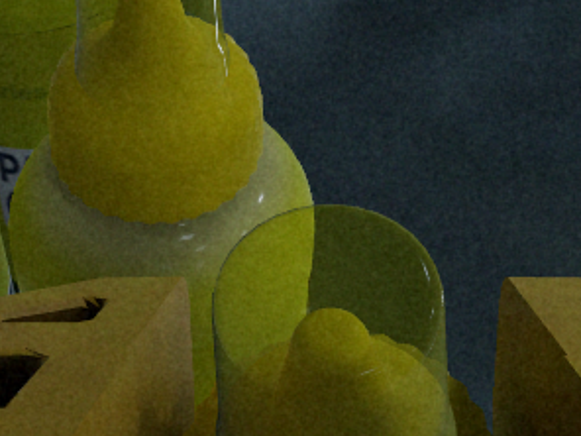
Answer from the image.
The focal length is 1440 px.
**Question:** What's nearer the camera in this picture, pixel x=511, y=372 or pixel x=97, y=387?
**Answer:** Pixel x=97, y=387

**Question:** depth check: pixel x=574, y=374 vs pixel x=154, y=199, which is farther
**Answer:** Pixel x=154, y=199

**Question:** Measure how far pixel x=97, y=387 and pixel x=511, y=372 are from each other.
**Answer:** About 3.3 centimetres

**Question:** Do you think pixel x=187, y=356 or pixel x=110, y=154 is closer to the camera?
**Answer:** Pixel x=187, y=356

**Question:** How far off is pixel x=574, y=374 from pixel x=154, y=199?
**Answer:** About 7.1 centimetres

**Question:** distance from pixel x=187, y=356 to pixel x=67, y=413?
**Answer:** About 3.3 centimetres

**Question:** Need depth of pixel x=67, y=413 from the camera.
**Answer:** About 6.5 centimetres

